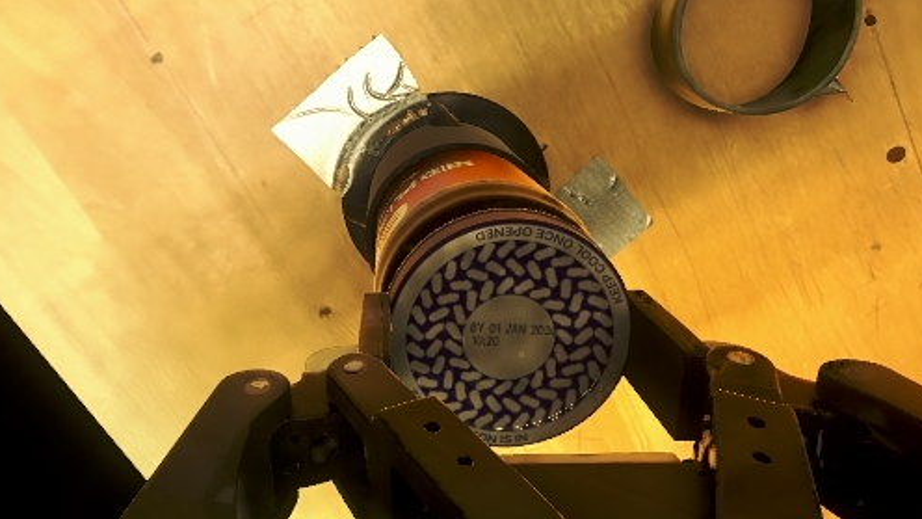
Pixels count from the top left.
The arm brings its fingertips to the tape roll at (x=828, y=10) by translating the gripper 17.1 cm right, 9.2 cm up and 13.1 cm forward.
The approach depth from the fingertips to the black holder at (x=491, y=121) is about 13.3 cm.
To point right at the black holder, the image-frame shift for the gripper is up.
